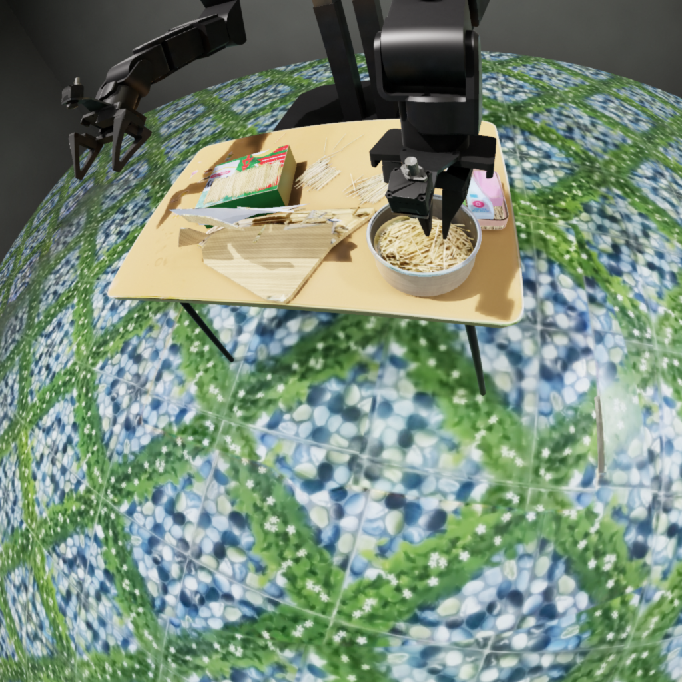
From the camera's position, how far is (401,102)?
0.688ft

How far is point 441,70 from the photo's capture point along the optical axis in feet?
0.56

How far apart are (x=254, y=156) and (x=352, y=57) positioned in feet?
1.68

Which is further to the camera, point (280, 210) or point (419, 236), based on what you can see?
point (419, 236)

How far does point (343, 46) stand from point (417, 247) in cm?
67.4

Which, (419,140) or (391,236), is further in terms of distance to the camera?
(391,236)

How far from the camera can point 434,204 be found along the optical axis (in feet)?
1.14

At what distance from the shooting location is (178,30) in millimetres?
371

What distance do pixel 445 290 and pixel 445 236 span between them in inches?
2.14

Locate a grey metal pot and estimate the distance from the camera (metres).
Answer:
(405, 281), 0.319 metres

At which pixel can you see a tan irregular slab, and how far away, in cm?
(289,243), 41.0 cm

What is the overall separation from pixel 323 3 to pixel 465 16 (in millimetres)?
662

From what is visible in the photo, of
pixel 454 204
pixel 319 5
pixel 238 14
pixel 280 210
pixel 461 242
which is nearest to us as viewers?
pixel 454 204

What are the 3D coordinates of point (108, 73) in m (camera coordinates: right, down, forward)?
(-0.371, -0.426, 0.324)

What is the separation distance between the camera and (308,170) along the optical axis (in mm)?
484

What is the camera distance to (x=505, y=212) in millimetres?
354

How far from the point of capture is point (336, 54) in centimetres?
62.4

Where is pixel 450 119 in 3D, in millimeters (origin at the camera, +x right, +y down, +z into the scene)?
(78, -158, 197)

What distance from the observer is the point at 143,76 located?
0.34 metres
